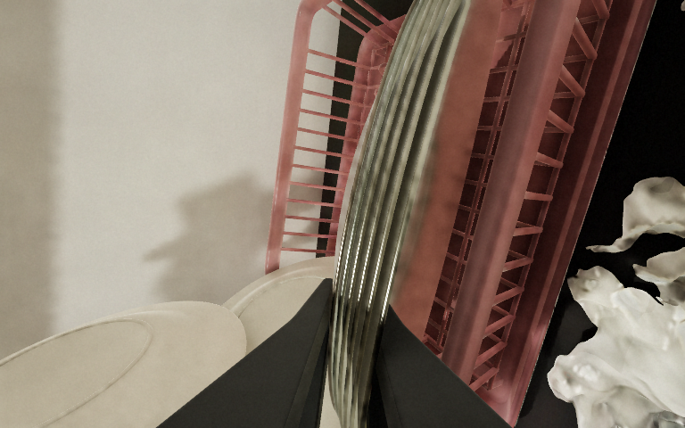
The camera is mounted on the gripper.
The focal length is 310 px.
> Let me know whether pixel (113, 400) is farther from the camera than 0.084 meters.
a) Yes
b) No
a
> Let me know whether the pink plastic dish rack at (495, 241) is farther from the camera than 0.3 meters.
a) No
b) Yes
a
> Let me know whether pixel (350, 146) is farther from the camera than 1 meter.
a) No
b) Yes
a
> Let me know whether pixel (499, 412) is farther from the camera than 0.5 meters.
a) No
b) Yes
a
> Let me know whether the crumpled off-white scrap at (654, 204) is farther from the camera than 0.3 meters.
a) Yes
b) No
b
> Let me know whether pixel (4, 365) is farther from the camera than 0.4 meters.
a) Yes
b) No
b
